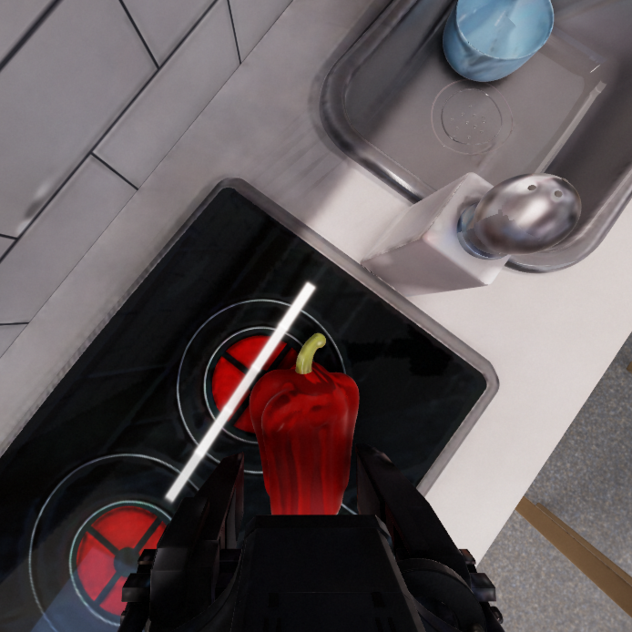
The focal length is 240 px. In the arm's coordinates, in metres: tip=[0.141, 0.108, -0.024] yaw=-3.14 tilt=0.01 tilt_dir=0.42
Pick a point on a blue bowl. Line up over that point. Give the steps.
Blue bowl: pixel (493, 42)
Where the gripper would land: (298, 453)
Offset right in the picture ≈ 0.181 m
Offset up in the picture ≈ 0.319 m
Picture right, in the arm's axes = (cos(yaw), sin(yaw)) = (cos(-3.14), sin(-3.14)) = (-1.000, -0.002)
Picture up, in the arm's axes = (-sin(yaw), cos(yaw)) = (0.002, -1.000)
Move = offset right × picture right + offset up × picture up = 0.181 × (-1.000, -0.002) + 0.319 × (0.002, -1.000) = (-0.180, -0.319) m
Target = tip + move = (0.141, 0.108) + (-0.180, -0.319) = (-0.039, -0.211) m
Distance to move = √((-0.180)² + (-0.319)²) = 0.366 m
Lined up before moving (within 0.02 m)? 0.366 ≥ 0.02, so no
